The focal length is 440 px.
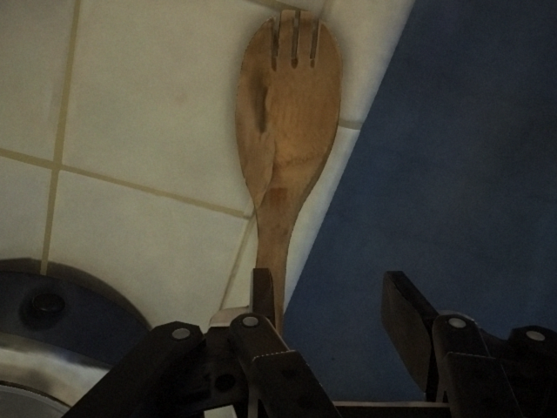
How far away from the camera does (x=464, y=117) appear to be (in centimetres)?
119.7

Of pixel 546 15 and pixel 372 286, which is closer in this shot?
pixel 546 15

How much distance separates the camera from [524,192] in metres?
1.310

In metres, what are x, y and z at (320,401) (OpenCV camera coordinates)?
(0.008, 0.037, 0.084)

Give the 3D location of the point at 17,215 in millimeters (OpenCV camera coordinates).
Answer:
(-149, 4, 246)

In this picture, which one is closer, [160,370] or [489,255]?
[160,370]

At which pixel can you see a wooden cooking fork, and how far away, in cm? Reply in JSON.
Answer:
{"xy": [290, 99], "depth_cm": 22.7}

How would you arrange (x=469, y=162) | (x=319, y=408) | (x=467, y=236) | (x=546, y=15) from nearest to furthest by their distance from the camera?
1. (x=319, y=408)
2. (x=546, y=15)
3. (x=469, y=162)
4. (x=467, y=236)

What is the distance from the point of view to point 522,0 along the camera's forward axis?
1.082 m

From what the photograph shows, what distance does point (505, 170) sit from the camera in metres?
1.274

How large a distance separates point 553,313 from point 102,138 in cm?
169.3

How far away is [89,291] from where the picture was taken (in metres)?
0.267

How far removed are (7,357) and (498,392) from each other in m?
0.232

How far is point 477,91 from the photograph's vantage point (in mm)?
1170

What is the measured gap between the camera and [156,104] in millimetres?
226

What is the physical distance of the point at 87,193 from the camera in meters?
0.244

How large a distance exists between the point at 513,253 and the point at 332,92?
1.388 meters

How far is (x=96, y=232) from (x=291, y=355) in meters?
0.192
